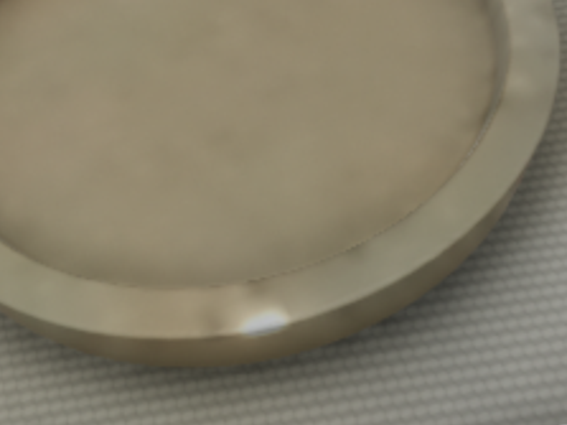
Q: In this image, which is closer: the surface at x=270, y=372 or the beige round plate @ x=306, y=19? Reply in plain English.
A: Comparing how far the surface at x=270, y=372 and the beige round plate @ x=306, y=19 are from the camera, the nearer is the surface at x=270, y=372.
Q: Please tell me the depth of the surface at x=75, y=255 as seen from the camera. A rough figure will do. Reply in plain English.
A: The image puts the surface at x=75, y=255 at a depth of 15 cm.
Q: What's the distance to the surface at x=550, y=47 from the camera position? A rough figure will do. Reply in plain English.
A: From the lens, the surface at x=550, y=47 is about 15 cm away.
Q: Give me the depth of the surface at x=563, y=159. A rough figure will do. Reply in plain English.
A: The depth of the surface at x=563, y=159 is 16 cm.
Q: Measured from the camera, is the surface at x=258, y=141 farther than the surface at x=123, y=329? Yes or no?
A: yes
Q: For this image, determine the depth of the surface at x=509, y=110. A rough figure will do. Reply in plain English.
A: From the viewpoint of this photo, the surface at x=509, y=110 is 15 cm away.
Q: Kindly provide the distance between the surface at x=270, y=372 and the surface at x=509, y=110. A rough figure will do. Reply in plain English.
A: Going straight from the surface at x=270, y=372 to the surface at x=509, y=110 covers 6 cm.
